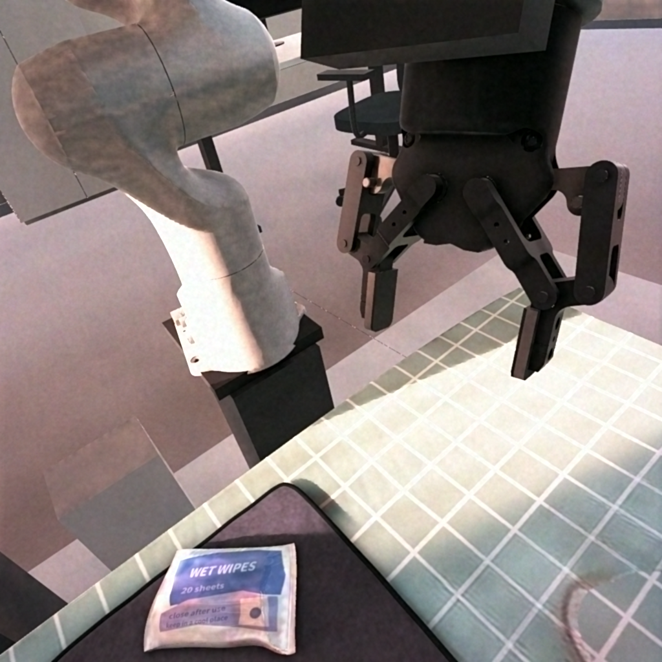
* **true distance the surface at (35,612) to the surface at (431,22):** 0.84 meters.
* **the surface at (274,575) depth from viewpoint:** 0.40 meters.
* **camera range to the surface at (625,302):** 1.60 meters.
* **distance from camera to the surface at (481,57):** 0.19 meters.
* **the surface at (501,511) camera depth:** 0.43 meters.
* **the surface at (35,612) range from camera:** 0.66 meters.
